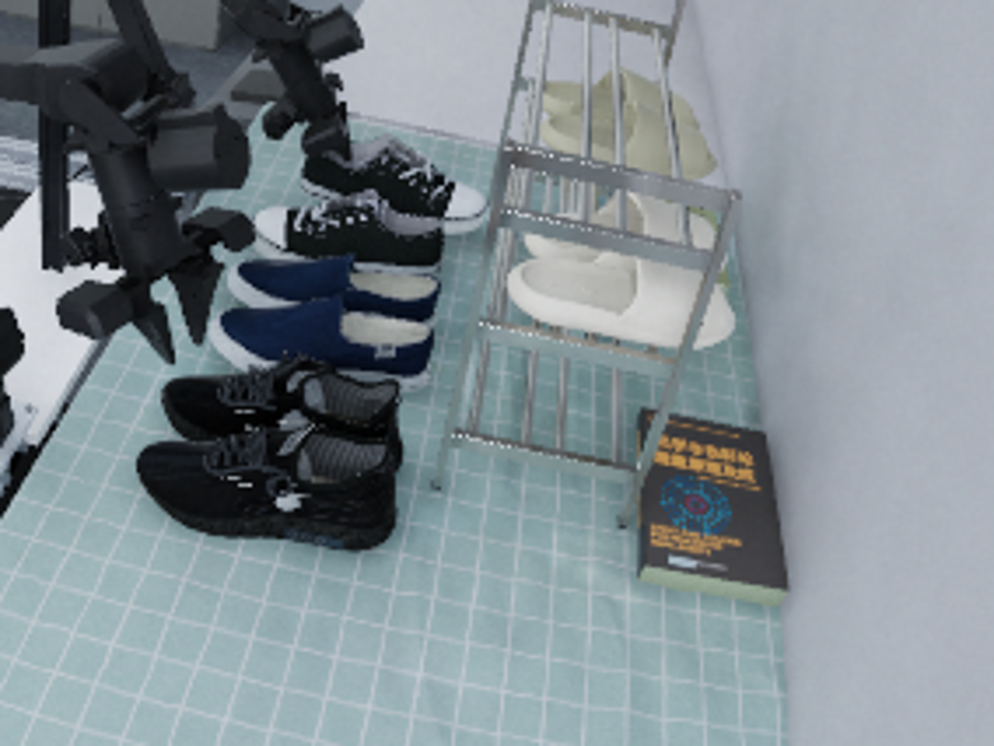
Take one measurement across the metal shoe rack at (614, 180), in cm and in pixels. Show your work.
Real size ≈ 21.6 cm
Edge pixels: (490, 220), (720, 269)
Apparent size = √((720 − 490)² + (269 − 220)²) = 235 px
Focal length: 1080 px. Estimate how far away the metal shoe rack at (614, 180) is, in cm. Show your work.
Depth = focal length × real size / apparent size = 1080 × 21.6 / 235 = 99.3 cm
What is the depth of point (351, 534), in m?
1.04
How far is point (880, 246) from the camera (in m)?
1.03
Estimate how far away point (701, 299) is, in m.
0.97
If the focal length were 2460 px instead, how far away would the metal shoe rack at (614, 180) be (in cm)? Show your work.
Depth = focal length × real size / apparent size = 2460 × 21.6 / 235 = 226.1 cm
